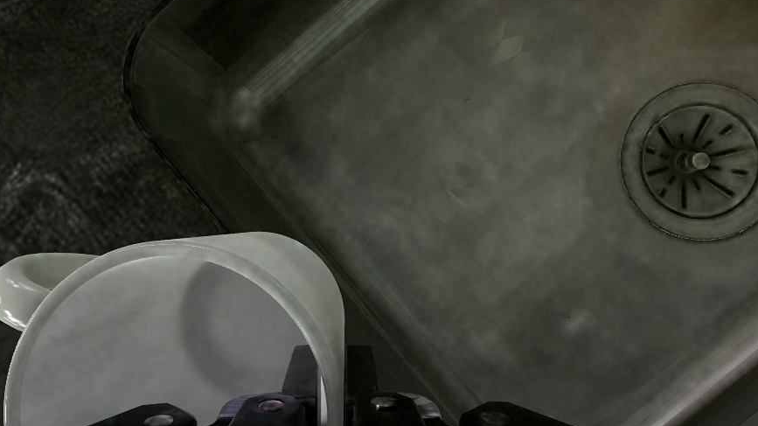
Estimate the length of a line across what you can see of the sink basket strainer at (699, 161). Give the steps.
Real span ≈ 8.3 cm
Opposite edges: (699, 105), (699, 217)
Span in the image = 217 - 105 = 112 px
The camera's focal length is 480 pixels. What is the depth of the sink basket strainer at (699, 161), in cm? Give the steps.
Distance = focal length · real span / span in the image = 480 · 8.3 / 112 = 35.6 cm
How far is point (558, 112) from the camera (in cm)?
35.4
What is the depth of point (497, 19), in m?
0.357
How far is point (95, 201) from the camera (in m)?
0.223
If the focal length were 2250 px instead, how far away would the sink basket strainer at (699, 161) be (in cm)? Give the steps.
Distance = focal length · real span / span in the image = 2250 · 8.3 / 112 = 166.7 cm
